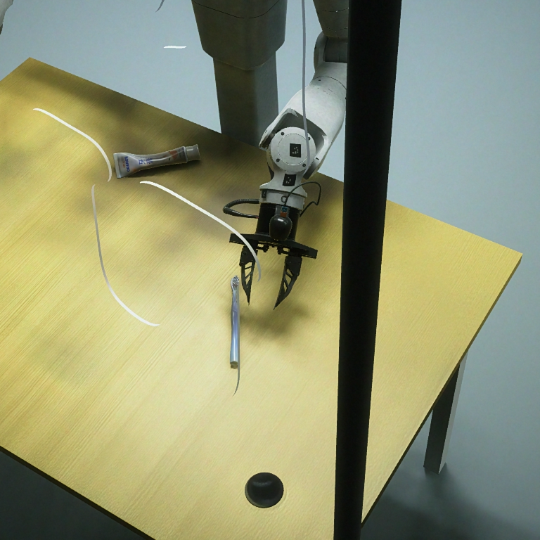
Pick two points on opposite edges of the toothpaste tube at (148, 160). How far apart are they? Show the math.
True size ≈ 14.8 cm
Endpoints: (114, 166), (186, 154)
Size in the image = √((186 − 114)² + (166 − 154)²) = 73 px
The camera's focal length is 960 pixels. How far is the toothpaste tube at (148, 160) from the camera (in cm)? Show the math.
Depth = focal length × true size ÷ size in the image = 960 × 14.8 ÷ 73 = 194.6 cm
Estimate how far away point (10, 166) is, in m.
1.968
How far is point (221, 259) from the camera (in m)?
1.783
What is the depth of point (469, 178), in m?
2.943
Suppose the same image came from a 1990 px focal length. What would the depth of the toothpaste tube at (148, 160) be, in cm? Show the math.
Depth = focal length × true size ÷ size in the image = 1990 × 14.8 ÷ 73 = 403.5 cm
